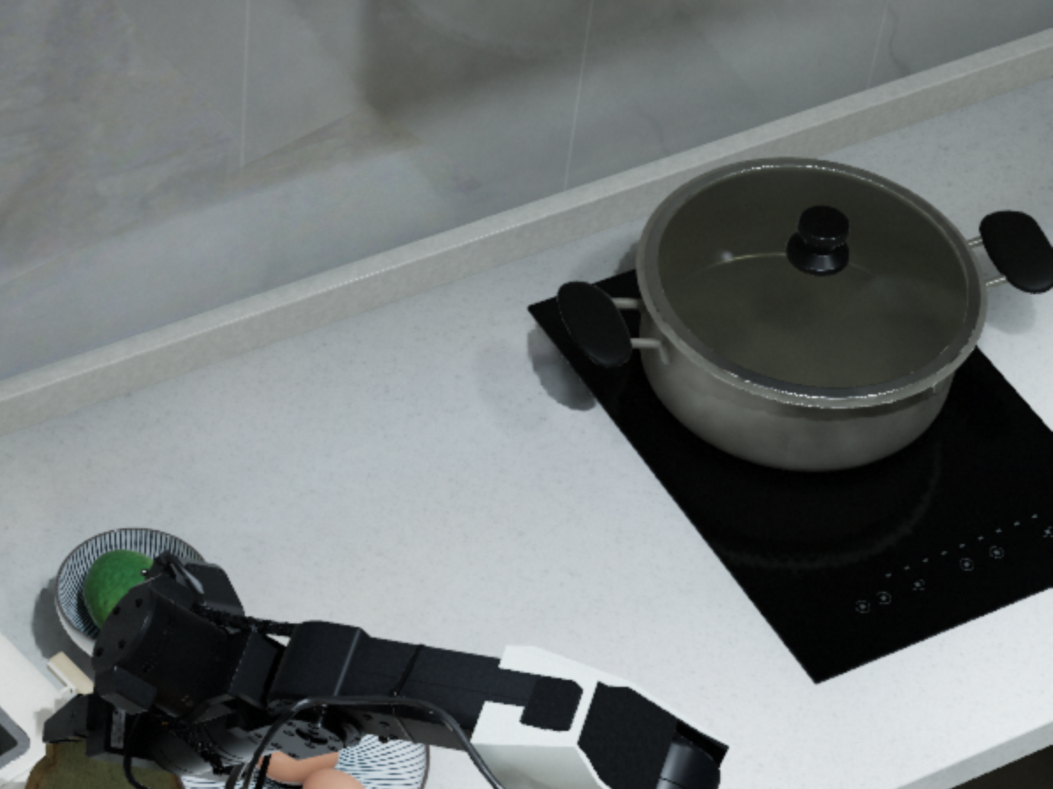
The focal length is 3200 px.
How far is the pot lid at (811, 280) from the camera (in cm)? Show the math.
Physical size ≈ 26.0 cm
Opposite edges: (646, 280), (978, 280)
Apparent size = 978 − 646 = 332 px
Depth = focal length × physical size / apparent size = 3200 × 26.0 / 332 = 250.6 cm
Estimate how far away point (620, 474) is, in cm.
247.2
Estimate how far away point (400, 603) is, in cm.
237.4
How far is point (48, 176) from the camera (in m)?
2.306
